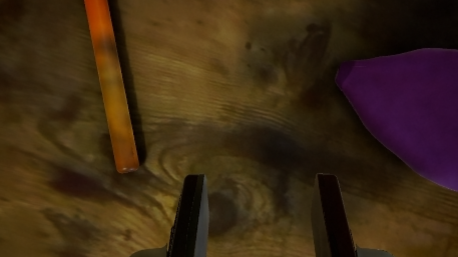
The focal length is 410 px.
Gripper pointing at the red-orange marker at <110, 76> with under 5 centimetres of offset from its axis?

no

In a straight line, how far is point <24, 138> from the fingertips in centimeters?

My estimate: 15.7 centimetres.

Is it a move to the right to line the TCP up with point <230, 130>?

no

how far forward along the tool axis is the red-orange marker at <110, 76> relative to the finger tips
Measure in centimeters.

9.6 centimetres.

Distance the end effector must still advance to draw level with point <230, 130> in centimeters?

9.5 centimetres or so.

In gripper-forward terms, how far away is point <323, 134> from the tips in centimeters?

9.9 centimetres in the pointing direction.

How far to the left or right of where the gripper is pointing is point <323, 134> in centimeters?

Roughly 3.8 centimetres to the right for point <323, 134>.

